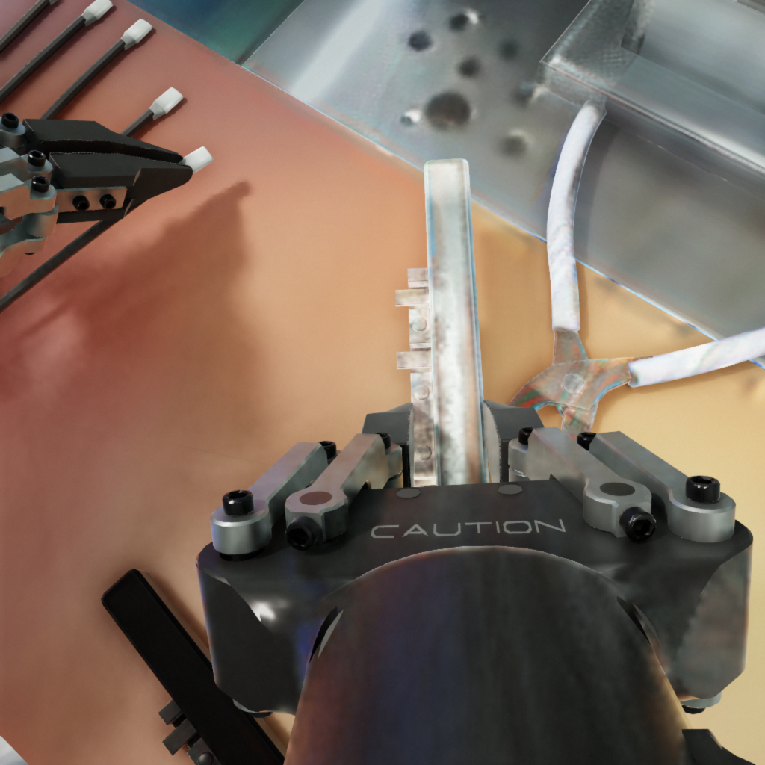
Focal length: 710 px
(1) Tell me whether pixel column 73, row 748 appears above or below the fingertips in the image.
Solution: Below.
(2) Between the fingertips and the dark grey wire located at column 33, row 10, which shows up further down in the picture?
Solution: The fingertips.
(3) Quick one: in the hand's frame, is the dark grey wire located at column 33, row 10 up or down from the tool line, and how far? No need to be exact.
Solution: Up by 6 inches.
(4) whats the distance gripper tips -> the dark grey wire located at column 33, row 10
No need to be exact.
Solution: Approximately 11 inches.
